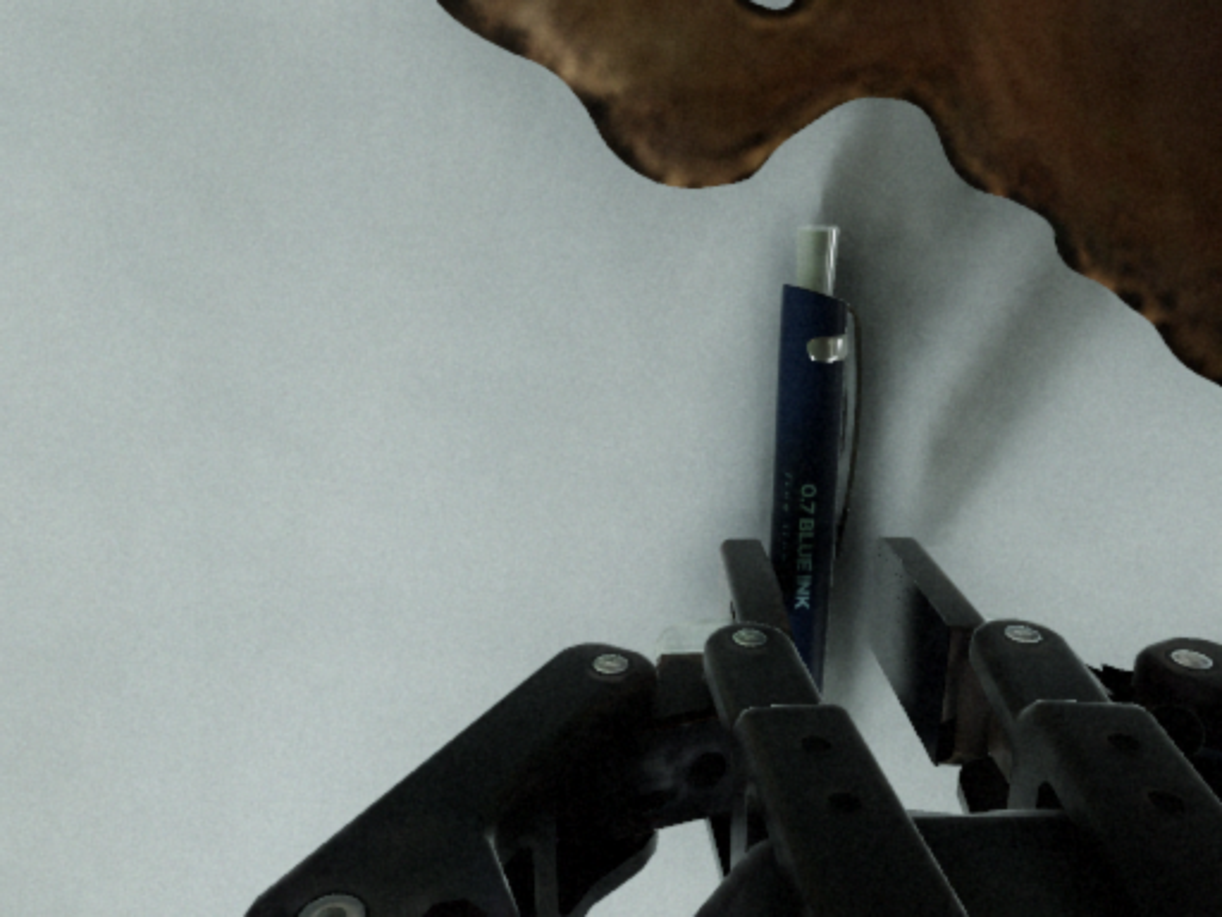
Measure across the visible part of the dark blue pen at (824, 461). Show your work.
Physical size ≈ 1.5 cm
Endpoints: (773, 459), (856, 463)
Apparent size = √((856 - 773)² + (463 - 459)²) = 83 px
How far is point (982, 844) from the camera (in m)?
0.090
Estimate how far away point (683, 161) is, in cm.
10.6
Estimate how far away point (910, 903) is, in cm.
7.3
